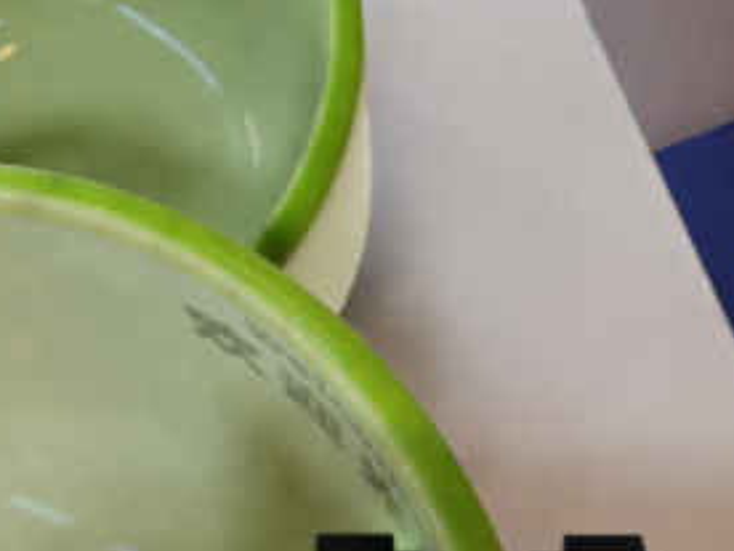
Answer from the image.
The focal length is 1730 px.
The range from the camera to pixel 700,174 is one hundred nine centimetres.
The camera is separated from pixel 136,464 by nineteen centimetres.
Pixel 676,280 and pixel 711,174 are eighty-one centimetres apart.
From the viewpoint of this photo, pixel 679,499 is twenty-nine centimetres away.
